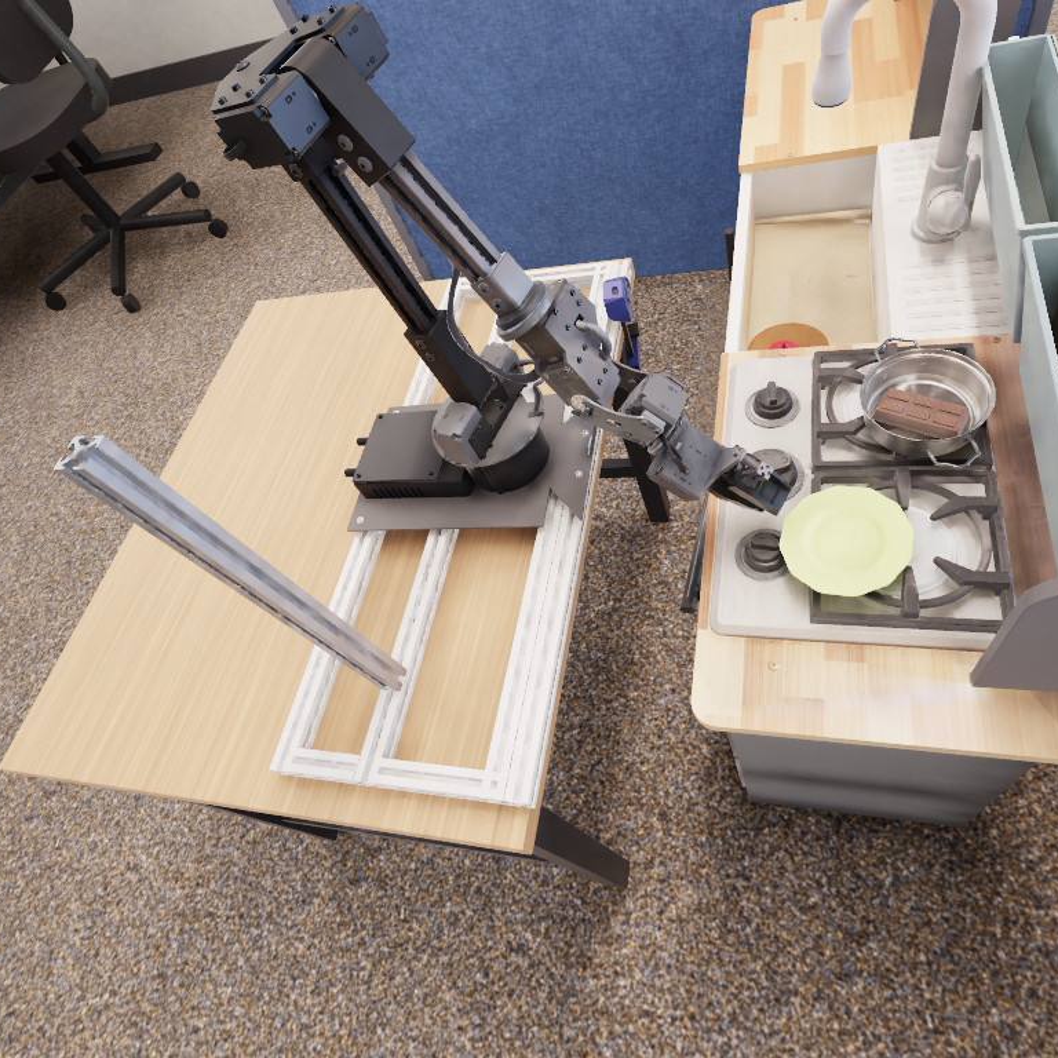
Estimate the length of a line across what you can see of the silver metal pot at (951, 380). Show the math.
Actual size ≈ 9.7 cm
Edges: (862, 382), (984, 421)
Apparent size = √((984 − 862)² + (421 − 382)²) = 128 px
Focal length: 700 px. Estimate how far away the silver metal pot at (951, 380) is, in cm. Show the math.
Distance from the camera = focal length × actual size / apparent size = 700 × 9.7 / 128 = 53.0 cm
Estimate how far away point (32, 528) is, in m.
1.73
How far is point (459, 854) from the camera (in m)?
1.05
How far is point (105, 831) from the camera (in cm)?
122.5
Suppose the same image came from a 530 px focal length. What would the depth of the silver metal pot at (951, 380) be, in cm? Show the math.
Distance from the camera = focal length × actual size / apparent size = 530 × 9.7 / 128 = 40.2 cm
